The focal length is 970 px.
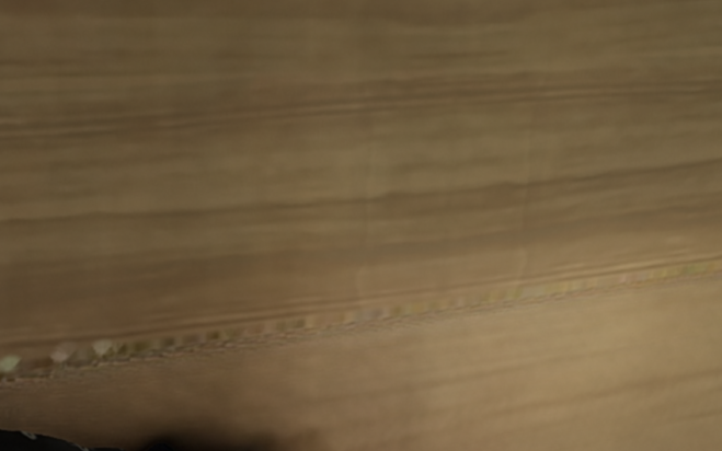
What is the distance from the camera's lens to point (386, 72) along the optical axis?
0.558 m

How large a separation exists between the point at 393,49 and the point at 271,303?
16.9 centimetres

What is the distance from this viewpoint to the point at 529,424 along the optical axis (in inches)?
27.50

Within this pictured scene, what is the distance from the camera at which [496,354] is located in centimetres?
66.4

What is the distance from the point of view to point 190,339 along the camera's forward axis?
1.912 ft

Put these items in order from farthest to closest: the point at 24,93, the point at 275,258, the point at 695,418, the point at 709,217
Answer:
the point at 695,418, the point at 709,217, the point at 275,258, the point at 24,93

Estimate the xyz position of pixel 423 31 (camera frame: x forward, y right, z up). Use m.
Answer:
(0.555, 0.036, 0.111)

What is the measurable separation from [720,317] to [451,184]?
0.257 metres

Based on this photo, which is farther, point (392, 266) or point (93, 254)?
point (392, 266)

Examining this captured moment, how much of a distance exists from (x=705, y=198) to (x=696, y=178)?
18 mm

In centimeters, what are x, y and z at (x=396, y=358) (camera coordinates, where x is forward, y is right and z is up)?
(63.8, 2.3, -8.7)

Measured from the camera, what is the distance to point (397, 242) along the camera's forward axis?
0.604 m

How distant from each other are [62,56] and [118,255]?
0.117 m

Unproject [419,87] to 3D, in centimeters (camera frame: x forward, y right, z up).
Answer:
(56.8, 3.4, 8.1)

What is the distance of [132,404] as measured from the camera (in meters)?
0.587

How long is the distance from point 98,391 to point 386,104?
0.786 feet

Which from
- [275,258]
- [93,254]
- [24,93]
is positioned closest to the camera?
[24,93]

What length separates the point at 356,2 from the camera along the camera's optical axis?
0.536 metres

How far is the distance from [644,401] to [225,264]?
1.135ft

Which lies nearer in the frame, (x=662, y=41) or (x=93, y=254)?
(x=93, y=254)

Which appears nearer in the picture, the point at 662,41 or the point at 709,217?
the point at 662,41

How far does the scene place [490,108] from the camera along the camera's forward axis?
0.589 meters

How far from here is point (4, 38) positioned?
483mm
